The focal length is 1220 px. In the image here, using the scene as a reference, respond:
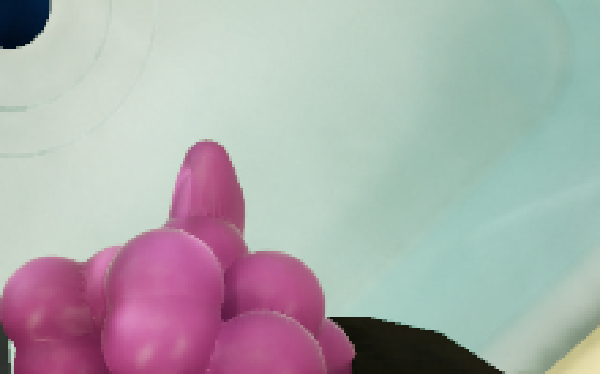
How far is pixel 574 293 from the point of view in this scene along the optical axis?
0.676 feet

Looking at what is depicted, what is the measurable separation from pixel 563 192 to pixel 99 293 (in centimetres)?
12.4

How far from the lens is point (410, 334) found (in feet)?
0.477

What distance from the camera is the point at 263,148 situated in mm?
254

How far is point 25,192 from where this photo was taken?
0.827 feet

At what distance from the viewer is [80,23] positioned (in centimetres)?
24.8

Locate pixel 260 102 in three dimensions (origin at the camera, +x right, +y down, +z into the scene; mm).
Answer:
(-8, -17, 252)

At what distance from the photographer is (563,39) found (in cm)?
25.3

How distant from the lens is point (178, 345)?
0.119 meters

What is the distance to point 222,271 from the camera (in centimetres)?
13.1

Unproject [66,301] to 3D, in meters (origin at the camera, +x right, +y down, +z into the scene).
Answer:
(-0.024, 0.012, 0.126)

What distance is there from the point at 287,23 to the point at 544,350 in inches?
3.35

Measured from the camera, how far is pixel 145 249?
12.3 centimetres

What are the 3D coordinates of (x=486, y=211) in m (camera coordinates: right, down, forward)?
(0.037, 0.005, 0.247)
